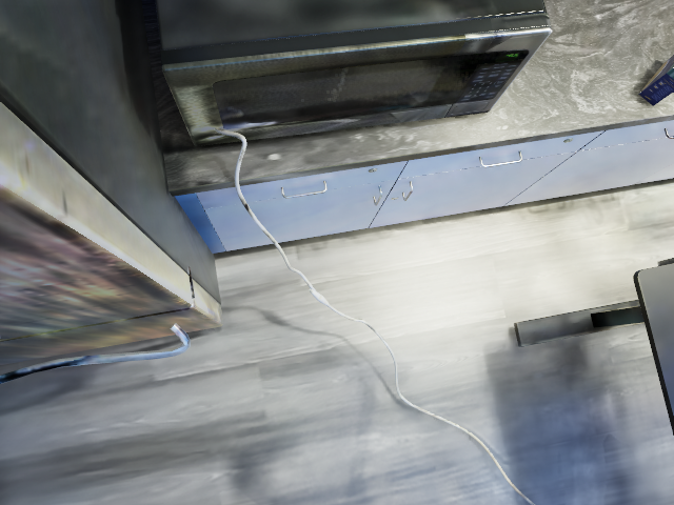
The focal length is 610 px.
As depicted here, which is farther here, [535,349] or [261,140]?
[535,349]

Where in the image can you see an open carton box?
(657, 84)

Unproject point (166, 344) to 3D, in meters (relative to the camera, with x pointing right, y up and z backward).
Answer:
(-0.574, -0.311, -2.054)

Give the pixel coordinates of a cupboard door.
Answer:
(641, 154)

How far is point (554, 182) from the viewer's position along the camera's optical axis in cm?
190.6

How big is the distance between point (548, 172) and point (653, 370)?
36.95 inches

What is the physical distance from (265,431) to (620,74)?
1.49 metres

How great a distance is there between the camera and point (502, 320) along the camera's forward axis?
2.16m

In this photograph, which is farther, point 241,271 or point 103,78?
point 241,271

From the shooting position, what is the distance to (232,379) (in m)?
2.05

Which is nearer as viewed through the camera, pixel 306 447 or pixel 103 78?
pixel 103 78

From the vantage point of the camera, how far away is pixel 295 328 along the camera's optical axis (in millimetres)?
2099

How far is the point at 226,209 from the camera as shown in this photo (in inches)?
59.92

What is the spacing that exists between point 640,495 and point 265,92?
191.1 centimetres

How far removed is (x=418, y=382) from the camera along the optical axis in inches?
82.65

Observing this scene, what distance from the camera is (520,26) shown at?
1.02 metres

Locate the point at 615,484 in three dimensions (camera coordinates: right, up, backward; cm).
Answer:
(95.7, -79.7, -209.0)

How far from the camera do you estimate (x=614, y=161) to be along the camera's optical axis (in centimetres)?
177.4

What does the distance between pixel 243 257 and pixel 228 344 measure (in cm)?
30.6
